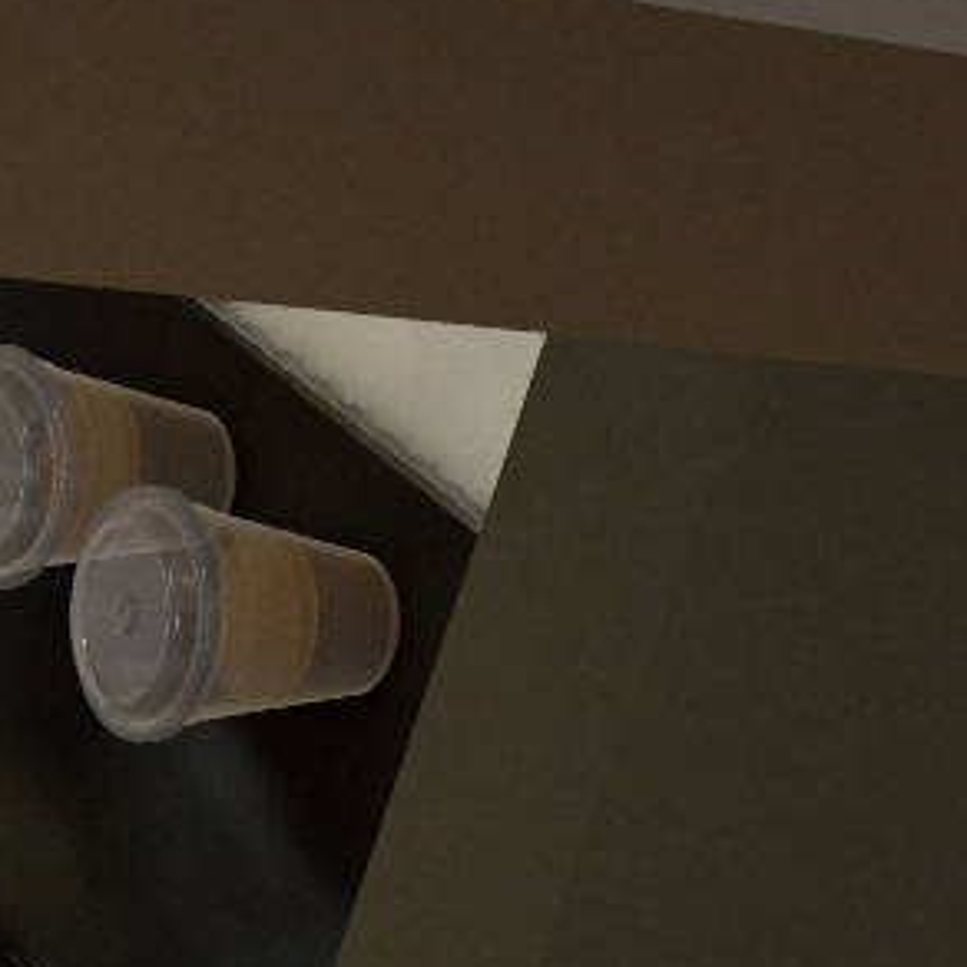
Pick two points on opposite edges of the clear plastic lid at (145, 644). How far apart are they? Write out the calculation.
Physical size ≈ 9.3 cm
Opposite edges: (145, 486), (145, 741)
Size in pixels = 741 - 486 = 255 px
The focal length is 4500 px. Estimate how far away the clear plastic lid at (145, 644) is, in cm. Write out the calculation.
Distance from the camera = focal length * physical size / size in pixels = 4500 * 9.3 / 255 = 164.1 cm
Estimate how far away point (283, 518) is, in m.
1.740
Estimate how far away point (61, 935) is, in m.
1.849
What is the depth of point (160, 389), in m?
1.809
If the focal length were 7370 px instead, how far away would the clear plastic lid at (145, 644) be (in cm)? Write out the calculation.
Distance from the camera = focal length * physical size / size in pixels = 7370 * 9.3 / 255 = 268.8 cm
